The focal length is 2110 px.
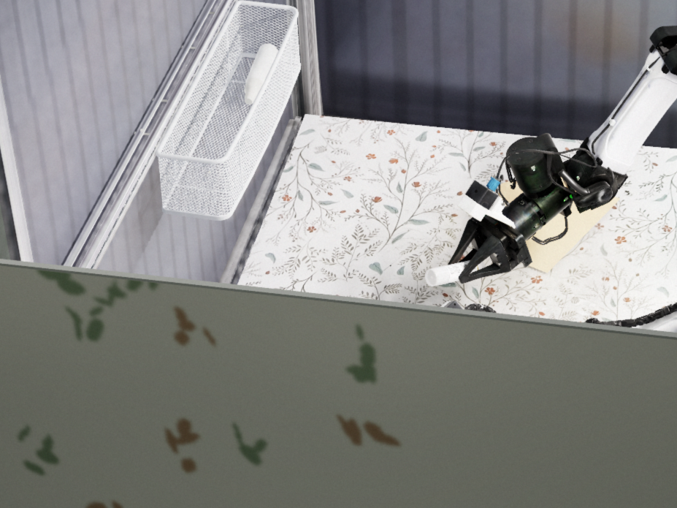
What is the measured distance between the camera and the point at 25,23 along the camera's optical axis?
2.344 metres

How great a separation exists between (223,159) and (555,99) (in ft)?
3.069

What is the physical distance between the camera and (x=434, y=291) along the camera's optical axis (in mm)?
3209

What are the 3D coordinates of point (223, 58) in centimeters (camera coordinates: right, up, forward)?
(-17.2, 29.2, 314.3)

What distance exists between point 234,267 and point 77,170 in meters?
0.759

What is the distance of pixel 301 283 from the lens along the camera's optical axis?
3.236 metres

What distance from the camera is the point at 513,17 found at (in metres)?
3.424

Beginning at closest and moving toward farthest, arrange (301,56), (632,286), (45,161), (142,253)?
(45,161)
(142,253)
(632,286)
(301,56)

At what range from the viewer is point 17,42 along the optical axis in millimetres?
2330

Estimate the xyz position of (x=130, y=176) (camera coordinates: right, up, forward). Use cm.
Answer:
(-26.6, 9.9, 268.6)

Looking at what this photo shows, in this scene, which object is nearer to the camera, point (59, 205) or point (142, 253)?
point (59, 205)

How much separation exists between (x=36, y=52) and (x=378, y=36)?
121.2 cm

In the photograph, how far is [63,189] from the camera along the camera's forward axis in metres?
2.529

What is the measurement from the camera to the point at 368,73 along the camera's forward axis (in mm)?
3577

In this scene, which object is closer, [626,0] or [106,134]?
[106,134]

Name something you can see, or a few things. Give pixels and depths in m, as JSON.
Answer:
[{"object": "white mesh basket", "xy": [232, 12], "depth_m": 3.017}]

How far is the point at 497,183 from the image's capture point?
2.976m

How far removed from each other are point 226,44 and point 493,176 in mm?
610
